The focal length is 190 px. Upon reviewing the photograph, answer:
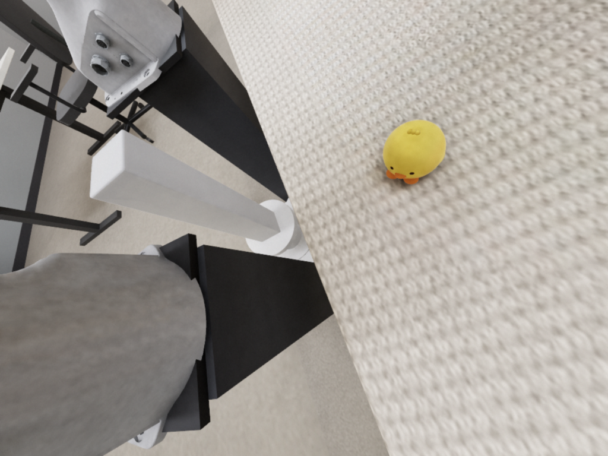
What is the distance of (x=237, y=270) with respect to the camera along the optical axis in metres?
0.242

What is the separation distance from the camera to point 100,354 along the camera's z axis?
122mm

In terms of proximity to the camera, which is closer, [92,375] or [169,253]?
[92,375]

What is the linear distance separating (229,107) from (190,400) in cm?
51.1

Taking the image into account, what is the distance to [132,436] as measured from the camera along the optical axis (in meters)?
0.148

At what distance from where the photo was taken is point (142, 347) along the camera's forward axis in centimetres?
14.0

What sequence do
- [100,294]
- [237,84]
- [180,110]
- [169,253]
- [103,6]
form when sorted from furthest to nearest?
[237,84], [180,110], [103,6], [169,253], [100,294]

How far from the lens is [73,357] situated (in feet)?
0.369

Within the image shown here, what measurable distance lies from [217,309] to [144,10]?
467mm

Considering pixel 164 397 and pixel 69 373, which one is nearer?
pixel 69 373

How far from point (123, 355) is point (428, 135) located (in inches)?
9.46

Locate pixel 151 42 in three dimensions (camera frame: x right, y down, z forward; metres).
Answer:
(-0.252, -0.307, 0.317)

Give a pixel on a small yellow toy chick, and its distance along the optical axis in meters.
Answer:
(420, 140), 0.111 meters

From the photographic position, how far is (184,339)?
0.163 metres

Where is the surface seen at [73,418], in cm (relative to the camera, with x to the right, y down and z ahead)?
(-13.6, 11.2, 11.3)

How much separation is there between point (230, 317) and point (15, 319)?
136 millimetres

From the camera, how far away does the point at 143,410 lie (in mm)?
146

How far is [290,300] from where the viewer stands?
335mm
